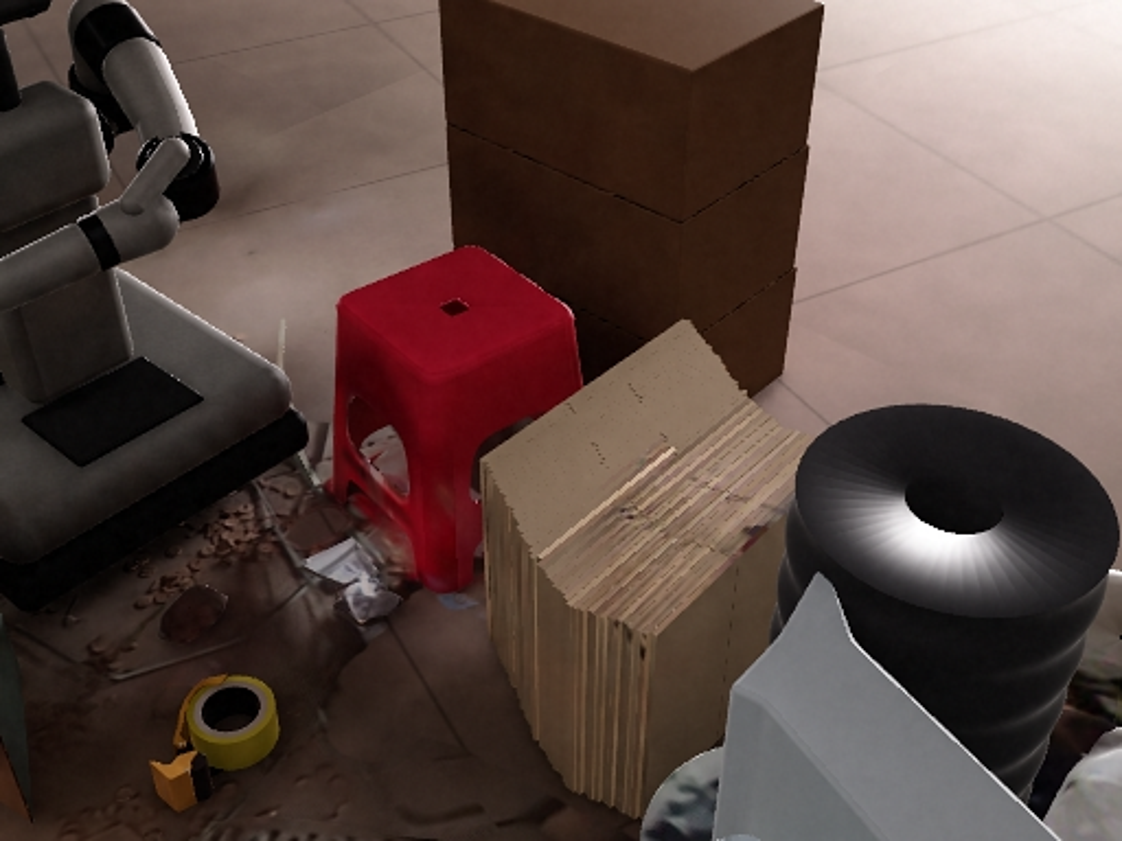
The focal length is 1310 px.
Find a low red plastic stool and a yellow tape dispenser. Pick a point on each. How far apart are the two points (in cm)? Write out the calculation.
Low red plastic stool: at (450, 362), depth ~ 168.1 cm
Yellow tape dispenser: at (246, 745), depth ~ 158.8 cm
Difference across the image ~ 52.5 cm
Depth difference = 168.1 - 158.8 = 9.3 cm
Distance = sqrt(difference across the image**2 + depth difference**2) = sqrt(52.5**2 + 9.3**2) = 53.3 cm
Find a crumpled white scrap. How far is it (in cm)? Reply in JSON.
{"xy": [347, 557], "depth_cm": 189.5}
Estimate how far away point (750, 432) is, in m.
1.61
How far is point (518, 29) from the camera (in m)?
1.81
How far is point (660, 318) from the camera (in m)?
1.90
